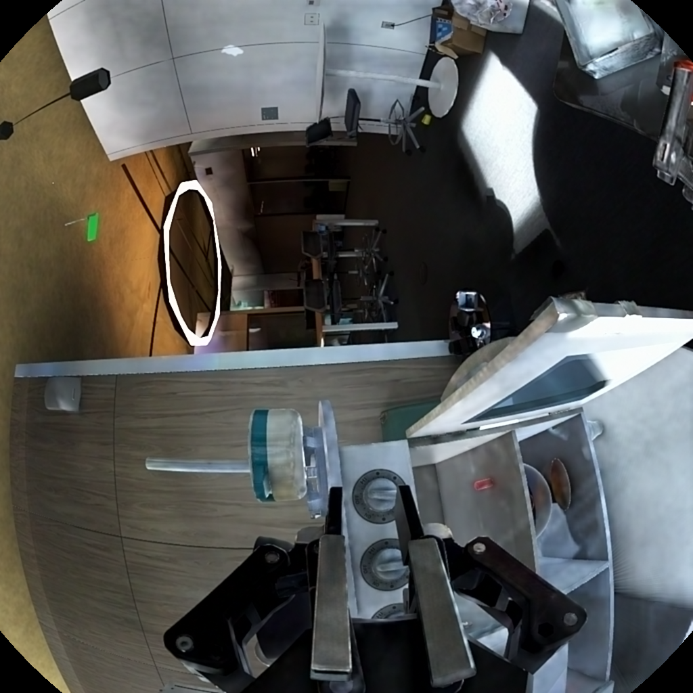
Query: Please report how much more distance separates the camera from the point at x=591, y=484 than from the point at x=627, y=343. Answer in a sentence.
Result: The point at x=591, y=484 sits 16.6 centimetres further back.
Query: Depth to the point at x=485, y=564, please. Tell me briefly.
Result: Roughly 8.5 centimetres.
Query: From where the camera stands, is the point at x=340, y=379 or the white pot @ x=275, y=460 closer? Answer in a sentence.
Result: The closer one is the white pot @ x=275, y=460.
